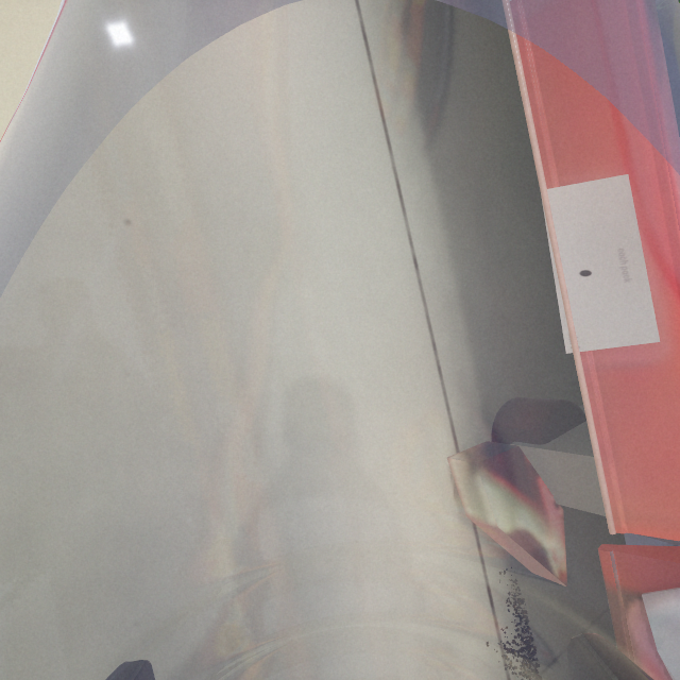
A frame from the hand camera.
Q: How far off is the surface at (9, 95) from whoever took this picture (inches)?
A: 6.4 in
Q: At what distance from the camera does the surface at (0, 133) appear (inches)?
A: 6.3 in
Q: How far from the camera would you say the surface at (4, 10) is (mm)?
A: 163 mm
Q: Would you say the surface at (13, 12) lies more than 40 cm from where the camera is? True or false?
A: false
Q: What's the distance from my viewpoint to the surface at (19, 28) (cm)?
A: 16.5 cm
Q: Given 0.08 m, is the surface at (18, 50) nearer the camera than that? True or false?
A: false
